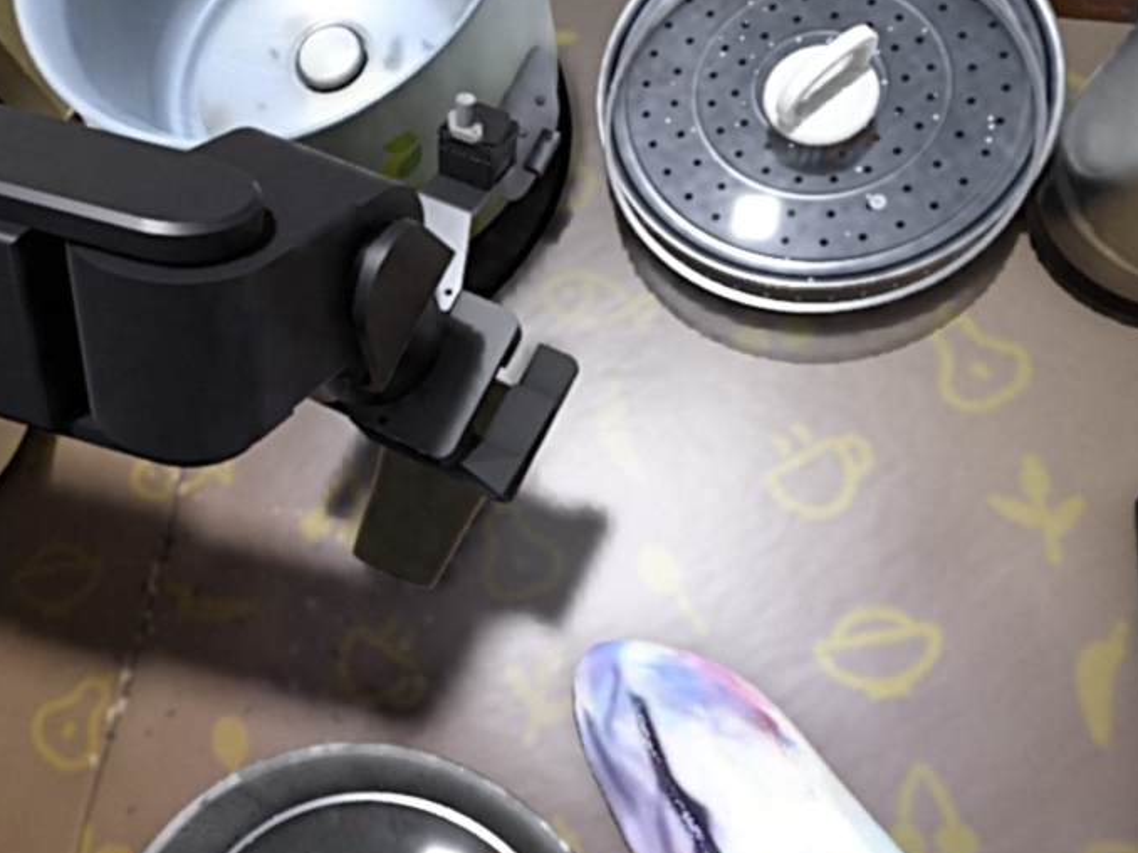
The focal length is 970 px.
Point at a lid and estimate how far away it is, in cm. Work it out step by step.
Position in the image: (774, 93)
Edges: (604, 125), (1045, 125)
Span in the image = 1045 − 604 = 441 px
Physical span ≈ 22.2 cm
Distance from the camera = focal length × physical span / span in the image = 970 × 22.2 / 441 = 48.8 cm
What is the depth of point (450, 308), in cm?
38.4
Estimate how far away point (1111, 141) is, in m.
0.448
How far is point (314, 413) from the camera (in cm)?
60.0
